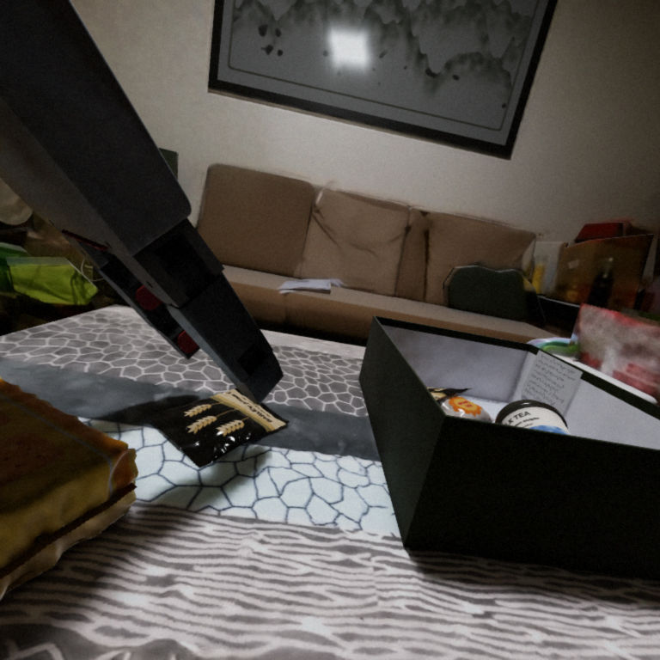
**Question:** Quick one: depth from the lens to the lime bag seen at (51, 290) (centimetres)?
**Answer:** 121.8

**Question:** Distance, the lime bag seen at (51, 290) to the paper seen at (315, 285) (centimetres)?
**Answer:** 100.7

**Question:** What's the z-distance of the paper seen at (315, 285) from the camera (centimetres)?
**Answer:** 144.5

